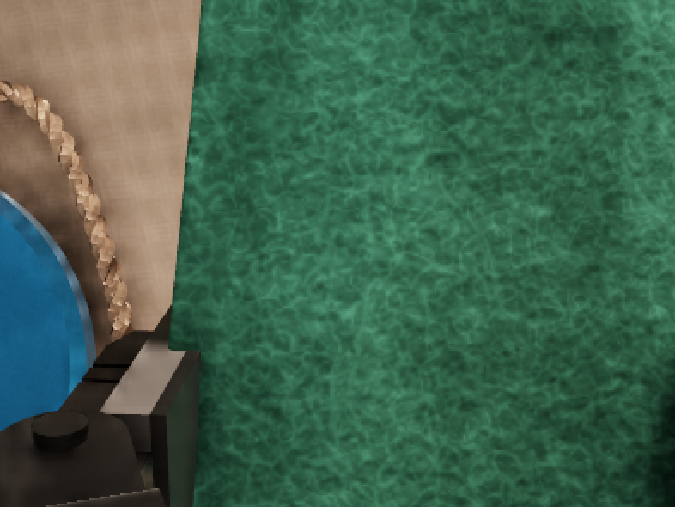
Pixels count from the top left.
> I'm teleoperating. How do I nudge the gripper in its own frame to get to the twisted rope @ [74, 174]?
9.0 cm left, 1.1 cm down, 14.3 cm forward
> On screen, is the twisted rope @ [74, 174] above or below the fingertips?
above
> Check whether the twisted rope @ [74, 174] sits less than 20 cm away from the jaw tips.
yep
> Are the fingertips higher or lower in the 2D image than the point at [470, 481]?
higher
